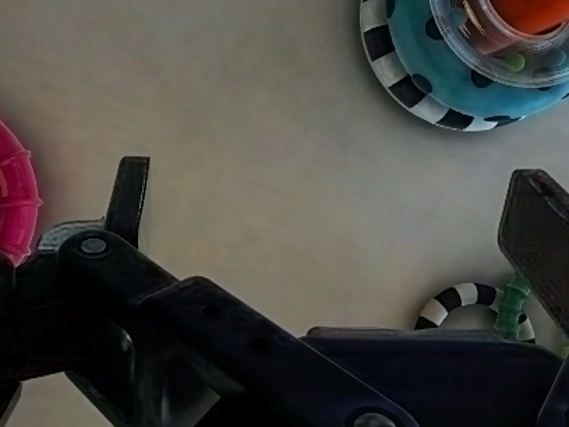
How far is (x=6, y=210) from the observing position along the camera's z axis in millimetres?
270

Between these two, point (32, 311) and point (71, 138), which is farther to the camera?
point (71, 138)

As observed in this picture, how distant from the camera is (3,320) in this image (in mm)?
108

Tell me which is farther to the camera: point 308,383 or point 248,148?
point 248,148

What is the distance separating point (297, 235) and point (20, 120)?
0.137 metres

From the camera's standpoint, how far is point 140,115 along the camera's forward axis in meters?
0.309

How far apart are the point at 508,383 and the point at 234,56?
246 millimetres

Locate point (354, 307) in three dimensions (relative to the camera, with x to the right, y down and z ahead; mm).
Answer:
(32, 43, 332)

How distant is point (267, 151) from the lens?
323 millimetres

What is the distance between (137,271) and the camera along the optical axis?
0.360 ft

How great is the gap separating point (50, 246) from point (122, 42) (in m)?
0.205

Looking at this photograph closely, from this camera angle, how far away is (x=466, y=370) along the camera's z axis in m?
0.101

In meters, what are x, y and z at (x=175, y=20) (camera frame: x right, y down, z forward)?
(-0.051, -0.090, 0.313)

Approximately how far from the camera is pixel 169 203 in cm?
31.2

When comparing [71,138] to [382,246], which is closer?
[71,138]

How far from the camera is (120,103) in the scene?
12.09 inches

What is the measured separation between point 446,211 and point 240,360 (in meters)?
0.269

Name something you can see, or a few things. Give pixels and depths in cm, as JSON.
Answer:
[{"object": "clear transparent ring", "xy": [529, 53], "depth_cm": 27.1}, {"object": "pink ring", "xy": [3, 212], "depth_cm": 27.0}]
